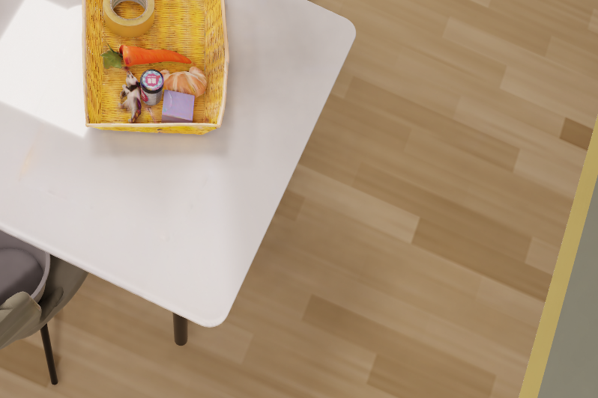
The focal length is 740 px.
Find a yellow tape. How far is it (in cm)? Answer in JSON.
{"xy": [130, 24], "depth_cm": 160.2}
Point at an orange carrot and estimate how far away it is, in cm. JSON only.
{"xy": [148, 57], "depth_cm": 160.6}
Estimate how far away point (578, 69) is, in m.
2.673
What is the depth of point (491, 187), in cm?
249.1
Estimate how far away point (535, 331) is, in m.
2.358
